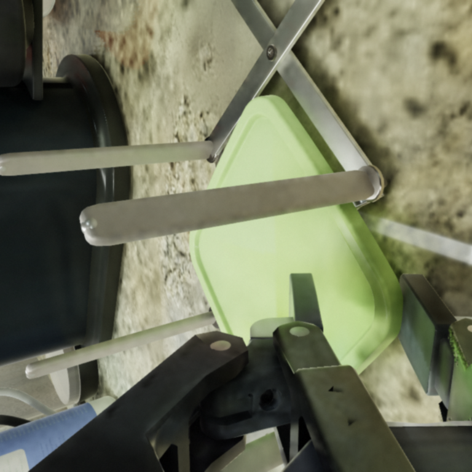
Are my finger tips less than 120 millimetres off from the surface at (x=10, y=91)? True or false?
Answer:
False.
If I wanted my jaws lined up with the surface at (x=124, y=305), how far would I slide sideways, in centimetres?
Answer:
13.7 centimetres left.
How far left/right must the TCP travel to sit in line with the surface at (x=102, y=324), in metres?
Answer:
0.159 metres left.
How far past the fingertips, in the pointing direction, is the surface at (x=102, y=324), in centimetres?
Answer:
23.9 centimetres.
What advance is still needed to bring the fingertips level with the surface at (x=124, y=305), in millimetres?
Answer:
229 millimetres.
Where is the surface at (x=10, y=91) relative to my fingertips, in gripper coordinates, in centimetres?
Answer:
18.6 centimetres left, 5.4 centimetres up, 20.3 centimetres forward.
